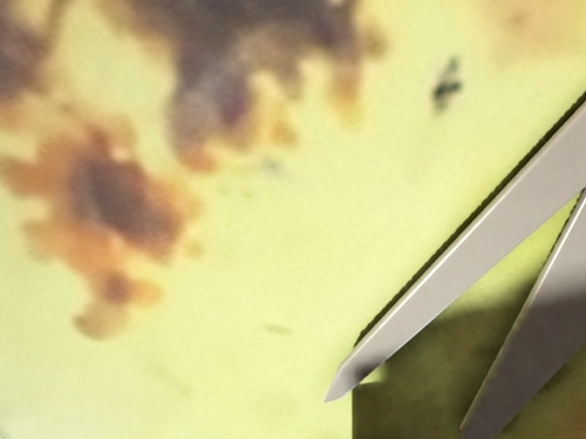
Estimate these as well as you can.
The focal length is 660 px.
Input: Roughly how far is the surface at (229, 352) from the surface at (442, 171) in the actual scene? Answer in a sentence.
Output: Going straight from the surface at (229, 352) to the surface at (442, 171) covers 2.0 inches.
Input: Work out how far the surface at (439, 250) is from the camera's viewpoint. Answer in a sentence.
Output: From the viewpoint of this photo, the surface at (439, 250) is 4.3 inches away.
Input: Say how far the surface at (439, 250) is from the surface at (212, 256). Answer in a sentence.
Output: The surface at (212, 256) lies at a distance from the surface at (439, 250) of about 1.5 inches.
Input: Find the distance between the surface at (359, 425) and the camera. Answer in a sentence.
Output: The surface at (359, 425) has a depth from the camera of 5.1 inches.
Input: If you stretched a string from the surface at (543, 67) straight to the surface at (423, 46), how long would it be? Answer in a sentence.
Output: Measured in 3D, the distance from the surface at (543, 67) to the surface at (423, 46) is 0.7 inches.
